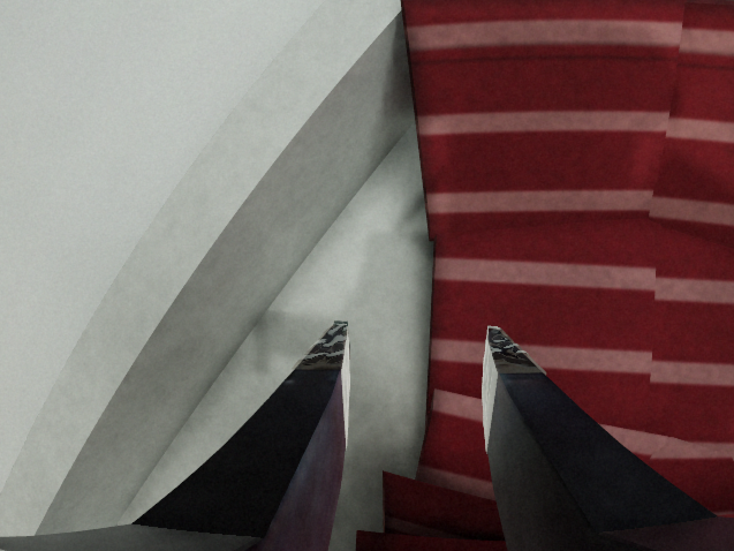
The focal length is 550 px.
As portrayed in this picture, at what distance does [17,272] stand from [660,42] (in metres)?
0.299

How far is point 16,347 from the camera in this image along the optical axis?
0.247 m

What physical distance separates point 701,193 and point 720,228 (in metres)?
0.013

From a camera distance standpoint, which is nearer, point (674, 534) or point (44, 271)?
point (674, 534)

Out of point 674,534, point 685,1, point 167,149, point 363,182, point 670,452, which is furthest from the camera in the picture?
point 167,149

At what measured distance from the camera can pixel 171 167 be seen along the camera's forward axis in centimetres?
22.9

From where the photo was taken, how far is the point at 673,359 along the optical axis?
0.493 feet

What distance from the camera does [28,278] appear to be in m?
0.249

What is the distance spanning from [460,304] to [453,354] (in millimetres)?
16

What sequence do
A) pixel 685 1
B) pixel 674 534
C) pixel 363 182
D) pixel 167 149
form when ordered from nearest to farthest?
pixel 674 534 → pixel 685 1 → pixel 363 182 → pixel 167 149

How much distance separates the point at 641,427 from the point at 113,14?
310 millimetres

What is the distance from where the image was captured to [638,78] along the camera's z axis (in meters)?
0.130

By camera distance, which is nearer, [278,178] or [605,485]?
[605,485]

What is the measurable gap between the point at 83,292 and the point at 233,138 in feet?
0.457

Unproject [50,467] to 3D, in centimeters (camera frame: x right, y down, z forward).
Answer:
(-10.7, 6.3, 15.5)

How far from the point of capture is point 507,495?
8.4cm

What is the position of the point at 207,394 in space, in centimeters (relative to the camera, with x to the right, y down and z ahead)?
(-6.3, 4.7, 20.7)

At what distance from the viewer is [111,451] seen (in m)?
0.170

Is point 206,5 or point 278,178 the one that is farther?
point 206,5

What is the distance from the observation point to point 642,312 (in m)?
0.154

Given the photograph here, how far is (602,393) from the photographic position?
158 mm

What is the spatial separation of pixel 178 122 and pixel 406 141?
0.107 m

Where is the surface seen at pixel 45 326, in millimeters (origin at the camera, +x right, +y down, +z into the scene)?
(-161, 25, 242)
